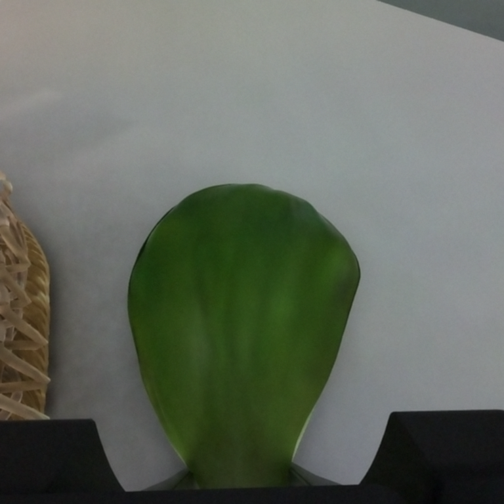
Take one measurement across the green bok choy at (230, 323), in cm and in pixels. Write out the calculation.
Actual size ≈ 12.0 cm
Opposite edges: (187, 468), (272, 188)
Size in pixels = √((272 − 187)² + (468 − 188)²) = 293 px
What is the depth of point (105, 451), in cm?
15.2
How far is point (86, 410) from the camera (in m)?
0.16
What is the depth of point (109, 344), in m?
0.18
